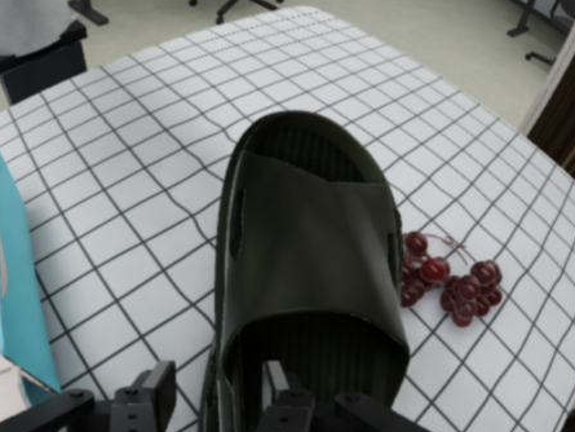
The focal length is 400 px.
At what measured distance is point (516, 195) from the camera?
446mm

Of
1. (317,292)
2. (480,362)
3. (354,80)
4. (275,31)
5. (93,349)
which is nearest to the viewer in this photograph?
(317,292)

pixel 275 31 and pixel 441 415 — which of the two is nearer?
pixel 441 415

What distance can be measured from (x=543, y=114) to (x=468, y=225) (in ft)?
3.174

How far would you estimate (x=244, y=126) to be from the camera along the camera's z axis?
44.1cm

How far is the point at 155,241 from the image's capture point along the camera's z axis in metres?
0.329

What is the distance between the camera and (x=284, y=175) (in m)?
0.213

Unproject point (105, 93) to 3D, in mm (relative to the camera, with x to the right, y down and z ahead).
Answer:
(-226, -160, 454)

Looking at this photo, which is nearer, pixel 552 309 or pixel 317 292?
pixel 317 292

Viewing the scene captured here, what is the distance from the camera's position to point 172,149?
40.3 centimetres

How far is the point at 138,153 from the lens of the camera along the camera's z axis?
0.393 meters

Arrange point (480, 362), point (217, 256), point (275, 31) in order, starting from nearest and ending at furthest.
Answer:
1. point (217, 256)
2. point (480, 362)
3. point (275, 31)

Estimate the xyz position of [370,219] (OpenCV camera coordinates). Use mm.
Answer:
(49, 2, 232)

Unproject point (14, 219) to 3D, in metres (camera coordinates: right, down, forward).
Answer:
(-0.213, -0.001, 0.262)

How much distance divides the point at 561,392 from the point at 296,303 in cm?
31.1

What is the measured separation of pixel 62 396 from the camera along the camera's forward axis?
0.106m

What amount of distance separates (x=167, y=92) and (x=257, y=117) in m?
0.121

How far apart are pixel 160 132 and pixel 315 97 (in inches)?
7.92

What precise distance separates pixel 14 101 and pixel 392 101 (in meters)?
0.574

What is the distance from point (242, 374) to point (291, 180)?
10.7 centimetres

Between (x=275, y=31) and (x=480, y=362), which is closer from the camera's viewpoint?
(x=480, y=362)

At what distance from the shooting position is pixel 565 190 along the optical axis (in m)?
0.479

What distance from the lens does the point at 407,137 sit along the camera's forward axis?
1.557ft
